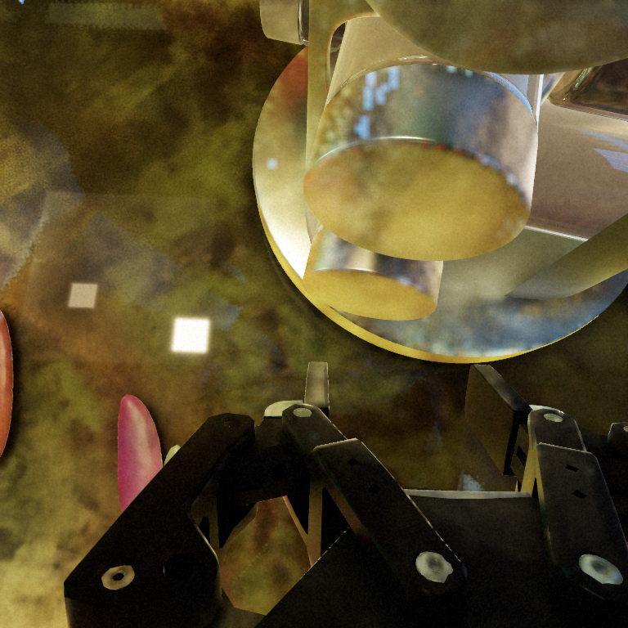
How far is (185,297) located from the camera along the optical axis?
0.684ft

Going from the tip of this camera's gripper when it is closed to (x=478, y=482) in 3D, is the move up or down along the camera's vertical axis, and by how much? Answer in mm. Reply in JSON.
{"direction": "down", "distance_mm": 46}

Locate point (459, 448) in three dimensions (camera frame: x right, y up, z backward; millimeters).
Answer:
(64, -59, -194)

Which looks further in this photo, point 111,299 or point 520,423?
point 111,299

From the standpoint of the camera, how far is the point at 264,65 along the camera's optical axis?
24.4 cm

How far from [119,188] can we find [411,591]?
220 mm

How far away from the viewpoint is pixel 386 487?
84mm

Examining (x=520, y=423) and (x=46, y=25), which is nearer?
(x=520, y=423)

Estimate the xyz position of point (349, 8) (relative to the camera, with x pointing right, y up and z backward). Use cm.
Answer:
(0.6, 5.3, -7.6)

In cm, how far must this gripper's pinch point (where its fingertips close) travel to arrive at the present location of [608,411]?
10.9

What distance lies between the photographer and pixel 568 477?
89 mm

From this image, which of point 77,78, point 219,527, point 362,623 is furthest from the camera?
point 77,78

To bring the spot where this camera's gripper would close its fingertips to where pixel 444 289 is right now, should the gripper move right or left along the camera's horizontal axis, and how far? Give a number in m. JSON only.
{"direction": "right", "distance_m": 0.024}

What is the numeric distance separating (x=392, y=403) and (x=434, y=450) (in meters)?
0.027

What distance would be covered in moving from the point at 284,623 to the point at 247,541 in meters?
0.129

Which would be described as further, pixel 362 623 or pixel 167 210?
pixel 167 210

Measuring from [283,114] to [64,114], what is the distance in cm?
12.0

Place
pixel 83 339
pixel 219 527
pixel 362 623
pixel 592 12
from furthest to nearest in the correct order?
1. pixel 83 339
2. pixel 219 527
3. pixel 362 623
4. pixel 592 12

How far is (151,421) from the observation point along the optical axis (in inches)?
7.46

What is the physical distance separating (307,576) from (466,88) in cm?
8.3

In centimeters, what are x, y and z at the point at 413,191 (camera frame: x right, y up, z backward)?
(1.8, 2.2, -7.8)

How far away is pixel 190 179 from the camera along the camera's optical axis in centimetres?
22.5

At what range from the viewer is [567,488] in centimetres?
8.6

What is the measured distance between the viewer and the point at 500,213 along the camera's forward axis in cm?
7.8

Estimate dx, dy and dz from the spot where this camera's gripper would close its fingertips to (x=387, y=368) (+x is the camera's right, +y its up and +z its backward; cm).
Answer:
(0.3, 0.2, -3.3)

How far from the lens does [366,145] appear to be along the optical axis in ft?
0.228

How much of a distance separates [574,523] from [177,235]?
0.195 m
